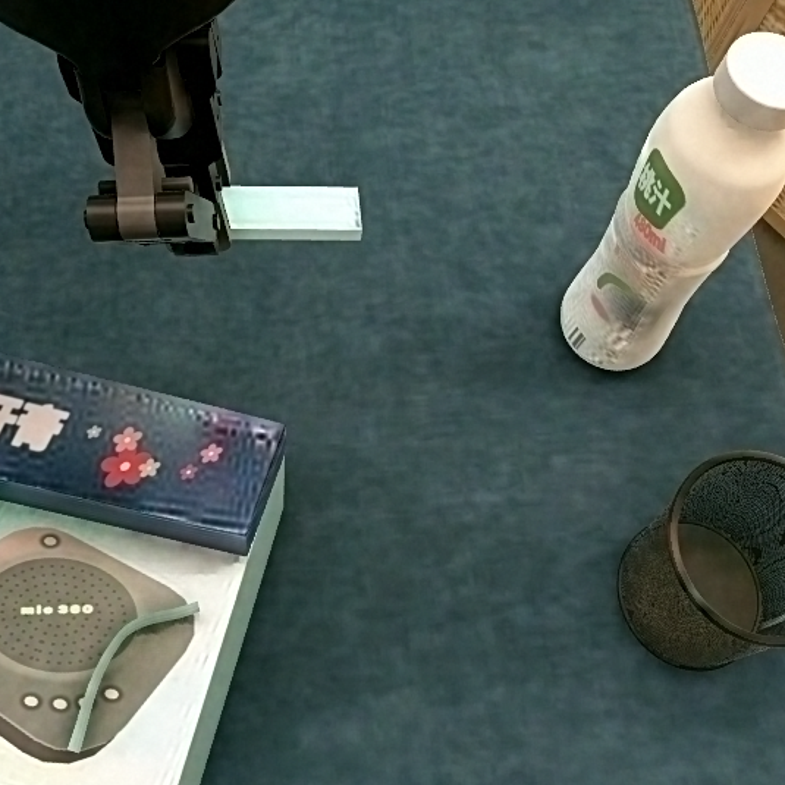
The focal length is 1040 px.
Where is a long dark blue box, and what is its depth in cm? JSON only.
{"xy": [13, 430], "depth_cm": 41.0}
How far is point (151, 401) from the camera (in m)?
0.425
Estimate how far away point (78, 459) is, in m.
0.409
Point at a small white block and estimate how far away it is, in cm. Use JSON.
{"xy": [263, 219], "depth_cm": 37.3}
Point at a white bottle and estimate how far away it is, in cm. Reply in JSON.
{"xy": [668, 231], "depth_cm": 48.6}
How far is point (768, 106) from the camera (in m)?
0.416
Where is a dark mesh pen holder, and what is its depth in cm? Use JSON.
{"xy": [710, 578], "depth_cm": 57.1}
